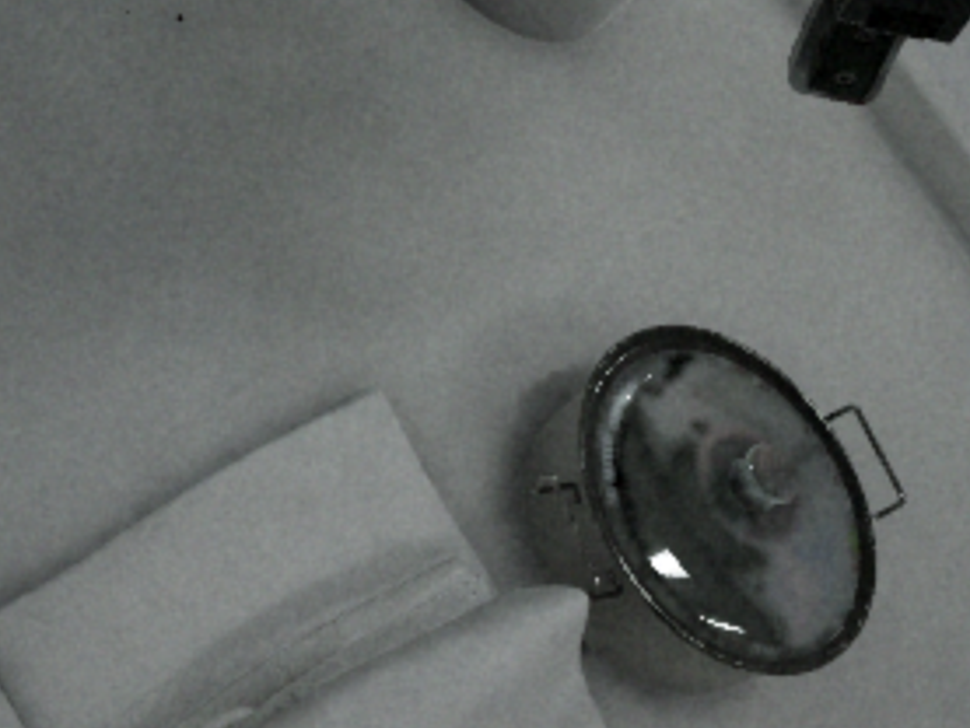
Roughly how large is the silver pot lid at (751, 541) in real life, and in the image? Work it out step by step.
Real span ≈ 9.3 cm
Edge pixels: (626, 354), (826, 653)
Span in pixels = √((826 − 626)² + (653 − 354)²) = 360 px
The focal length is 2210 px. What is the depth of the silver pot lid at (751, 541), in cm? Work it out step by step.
Depth = focal length × real span ÷ span in pixels = 2210 × 9.3 ÷ 360 = 57.1 cm
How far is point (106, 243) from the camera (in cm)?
57.6
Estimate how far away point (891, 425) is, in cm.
69.9
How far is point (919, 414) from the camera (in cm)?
70.9
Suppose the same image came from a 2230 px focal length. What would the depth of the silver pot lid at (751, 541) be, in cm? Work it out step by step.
Depth = focal length × real span ÷ span in pixels = 2230 × 9.3 ÷ 360 = 57.6 cm
